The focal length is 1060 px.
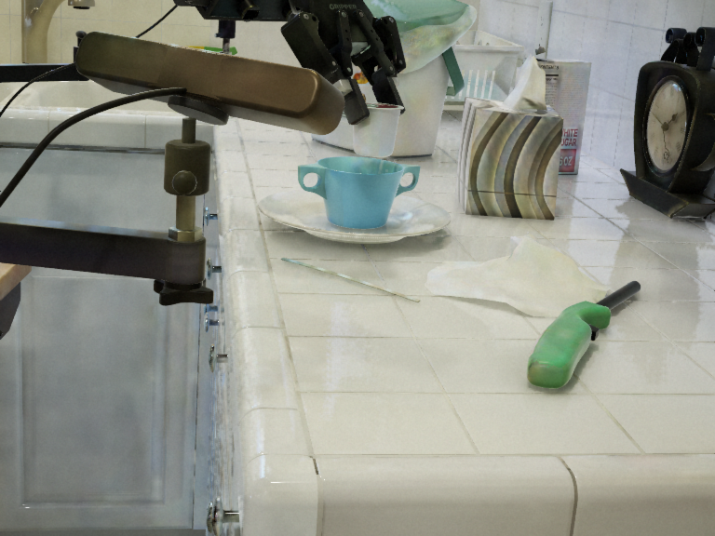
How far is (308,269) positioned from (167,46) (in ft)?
1.439

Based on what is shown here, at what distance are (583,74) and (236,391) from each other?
98.2 centimetres

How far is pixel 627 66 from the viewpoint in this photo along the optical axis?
1630mm

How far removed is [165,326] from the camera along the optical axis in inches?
78.70

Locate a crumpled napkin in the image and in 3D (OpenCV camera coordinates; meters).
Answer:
(551, 286), at (0.178, 0.017, 0.969)

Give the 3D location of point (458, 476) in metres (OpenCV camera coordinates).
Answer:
(0.060, 0.125, 0.632)

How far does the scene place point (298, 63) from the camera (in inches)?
98.91

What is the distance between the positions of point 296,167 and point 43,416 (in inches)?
32.52

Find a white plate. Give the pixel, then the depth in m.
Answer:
[411, 222], 1.199 m

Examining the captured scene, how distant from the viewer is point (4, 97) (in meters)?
2.271

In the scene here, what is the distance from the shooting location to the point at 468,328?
896 mm

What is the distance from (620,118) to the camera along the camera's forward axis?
165.4 centimetres

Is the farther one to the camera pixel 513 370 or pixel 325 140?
pixel 325 140

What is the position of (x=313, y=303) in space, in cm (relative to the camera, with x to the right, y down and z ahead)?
(-3.9, 3.1, 92.9)

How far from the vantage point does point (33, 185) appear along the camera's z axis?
187.7 cm

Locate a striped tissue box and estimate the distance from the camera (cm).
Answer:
(505,157), 127.9 cm

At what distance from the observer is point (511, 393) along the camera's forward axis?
2.512ft

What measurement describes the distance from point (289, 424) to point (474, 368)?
0.595 feet

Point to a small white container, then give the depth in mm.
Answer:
(373, 134), 972 mm

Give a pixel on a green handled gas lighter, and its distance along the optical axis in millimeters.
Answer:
(553, 348), 796 millimeters

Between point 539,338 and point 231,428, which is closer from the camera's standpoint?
point 539,338

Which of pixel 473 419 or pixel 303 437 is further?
pixel 473 419
